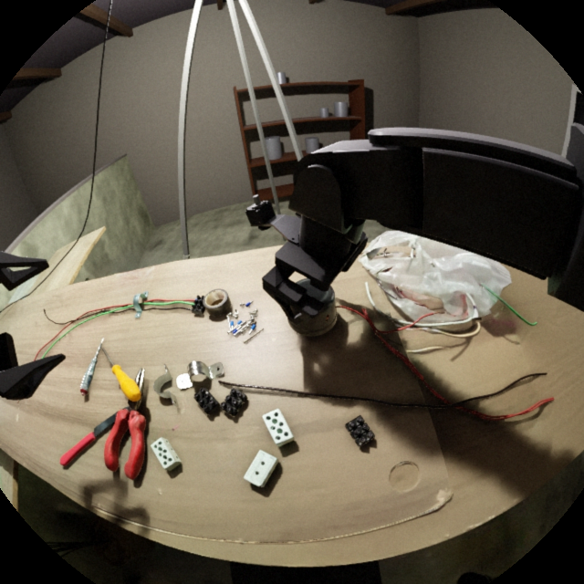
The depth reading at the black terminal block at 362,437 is 215 mm.
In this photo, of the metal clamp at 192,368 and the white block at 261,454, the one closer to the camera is the white block.
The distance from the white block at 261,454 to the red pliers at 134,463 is 161 mm.
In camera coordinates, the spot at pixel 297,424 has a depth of 249 mm.
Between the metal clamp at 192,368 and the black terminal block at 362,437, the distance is 219 mm.
